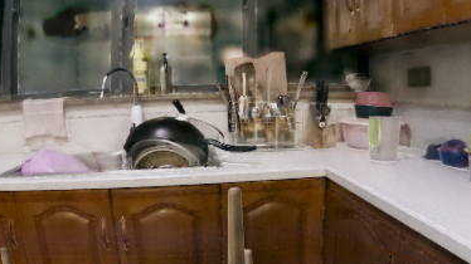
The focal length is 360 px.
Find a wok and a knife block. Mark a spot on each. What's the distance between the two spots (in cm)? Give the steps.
Wok: at (169, 135), depth ≈ 118.7 cm
Knife block: at (315, 128), depth ≈ 159.2 cm
Gap across the image ≈ 55.0 cm
Depth gap = 159.2 - 118.7 = 40.5 cm
Distance = √(gap across the image² + depth gap²) = √(55.0² + 40.5²) = 68.3 cm
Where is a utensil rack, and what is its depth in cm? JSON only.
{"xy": [281, 130], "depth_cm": 156.3}
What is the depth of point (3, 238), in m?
0.996
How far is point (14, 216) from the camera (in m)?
0.996
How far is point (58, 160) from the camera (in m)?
1.139
